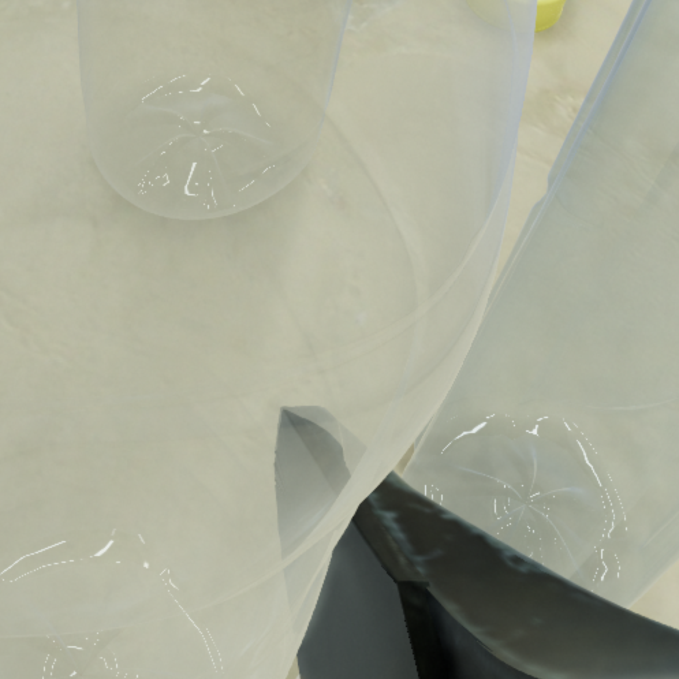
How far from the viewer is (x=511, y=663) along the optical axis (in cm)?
7.2

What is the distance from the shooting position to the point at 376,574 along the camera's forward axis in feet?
0.320

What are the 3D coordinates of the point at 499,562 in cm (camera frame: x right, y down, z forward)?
(1.3, 1.8, 9.6)

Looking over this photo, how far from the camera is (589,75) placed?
352 millimetres

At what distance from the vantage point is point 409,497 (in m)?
0.112

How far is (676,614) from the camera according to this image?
265 millimetres

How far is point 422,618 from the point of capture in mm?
89

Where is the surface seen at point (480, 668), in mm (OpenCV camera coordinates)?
(9, 21, 78)

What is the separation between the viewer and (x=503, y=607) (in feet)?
0.283

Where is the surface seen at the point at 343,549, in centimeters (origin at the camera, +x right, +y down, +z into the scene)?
(0.0, 2.0, 11.1)

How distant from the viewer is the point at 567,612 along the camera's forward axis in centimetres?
8.5

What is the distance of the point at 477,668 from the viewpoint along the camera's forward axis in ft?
0.258
